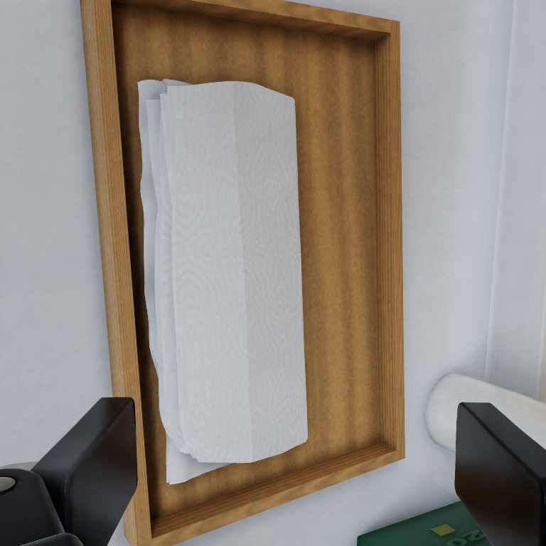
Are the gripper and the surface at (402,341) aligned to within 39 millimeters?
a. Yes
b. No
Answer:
b.
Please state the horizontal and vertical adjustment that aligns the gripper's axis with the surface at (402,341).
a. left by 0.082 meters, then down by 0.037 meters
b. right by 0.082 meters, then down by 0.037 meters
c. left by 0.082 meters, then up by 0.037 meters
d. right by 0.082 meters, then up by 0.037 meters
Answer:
b.
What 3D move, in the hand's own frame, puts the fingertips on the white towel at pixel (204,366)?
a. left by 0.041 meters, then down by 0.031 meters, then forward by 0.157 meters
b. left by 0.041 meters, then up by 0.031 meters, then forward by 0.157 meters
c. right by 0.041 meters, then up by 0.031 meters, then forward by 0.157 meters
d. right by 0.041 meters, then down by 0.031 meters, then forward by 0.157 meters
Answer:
a.
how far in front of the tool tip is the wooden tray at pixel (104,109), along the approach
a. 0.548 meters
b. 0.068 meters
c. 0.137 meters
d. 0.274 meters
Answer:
c.
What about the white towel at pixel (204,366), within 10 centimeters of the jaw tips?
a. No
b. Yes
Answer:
a.
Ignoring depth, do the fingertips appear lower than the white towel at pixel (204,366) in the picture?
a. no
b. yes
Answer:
b.
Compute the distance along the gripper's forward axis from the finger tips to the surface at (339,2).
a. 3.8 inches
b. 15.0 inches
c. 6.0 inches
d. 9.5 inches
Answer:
d.
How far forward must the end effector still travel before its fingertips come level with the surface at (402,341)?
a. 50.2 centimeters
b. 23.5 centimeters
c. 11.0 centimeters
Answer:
b.
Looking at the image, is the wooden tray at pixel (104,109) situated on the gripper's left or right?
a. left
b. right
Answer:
a.
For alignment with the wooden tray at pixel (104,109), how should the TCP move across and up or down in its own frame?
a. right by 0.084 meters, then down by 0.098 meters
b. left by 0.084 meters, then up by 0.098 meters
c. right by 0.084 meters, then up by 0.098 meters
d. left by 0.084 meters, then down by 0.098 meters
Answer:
b.
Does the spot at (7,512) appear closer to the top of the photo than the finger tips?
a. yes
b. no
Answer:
b.
